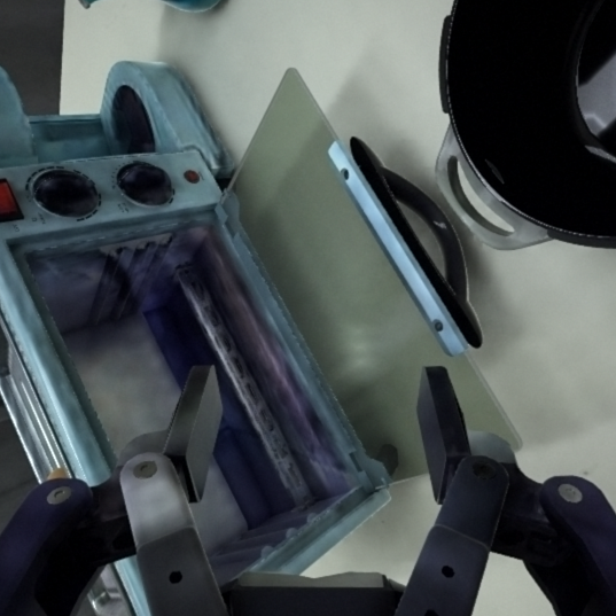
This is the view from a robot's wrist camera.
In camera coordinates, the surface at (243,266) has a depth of 39.5 cm.
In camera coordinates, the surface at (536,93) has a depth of 21.1 cm.
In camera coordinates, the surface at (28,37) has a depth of 84.6 cm.
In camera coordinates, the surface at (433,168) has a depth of 28.4 cm.
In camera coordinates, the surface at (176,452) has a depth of 12.7 cm.
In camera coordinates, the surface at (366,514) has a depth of 33.7 cm.
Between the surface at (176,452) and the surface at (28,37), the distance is 96.7 cm.
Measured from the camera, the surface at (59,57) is 89.2 cm away.
